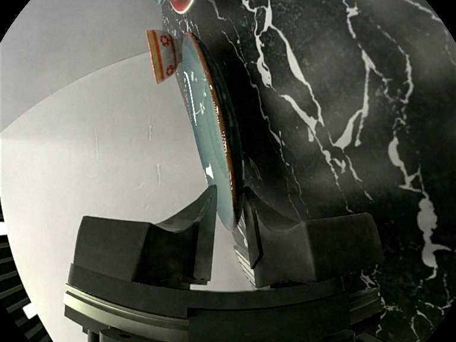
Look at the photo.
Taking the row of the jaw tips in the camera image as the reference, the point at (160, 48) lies above it.
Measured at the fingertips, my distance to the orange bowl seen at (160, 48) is 24.9 centimetres.
